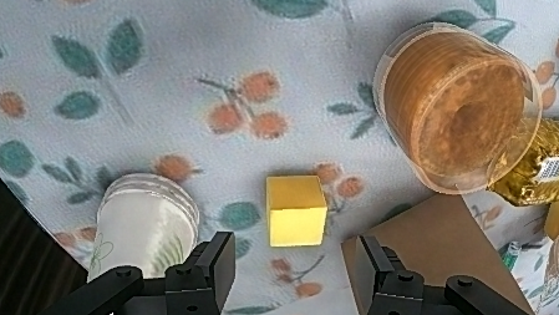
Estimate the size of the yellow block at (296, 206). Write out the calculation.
Actual span: about 4.7 cm
Endpoints: (296, 175), (296, 245)
Span in pixels = 245 - 175 = 70 px
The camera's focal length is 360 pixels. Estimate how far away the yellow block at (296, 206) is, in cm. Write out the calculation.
Depth = focal length * actual span / span in pixels = 360 * 4.7 / 70 = 24.2 cm
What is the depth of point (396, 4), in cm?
19.3
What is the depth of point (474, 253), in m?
0.231
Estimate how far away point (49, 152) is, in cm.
21.0
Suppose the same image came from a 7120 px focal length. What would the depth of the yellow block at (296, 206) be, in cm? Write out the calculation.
Depth = focal length * actual span / span in pixels = 7120 * 4.7 / 70 = 478.1 cm
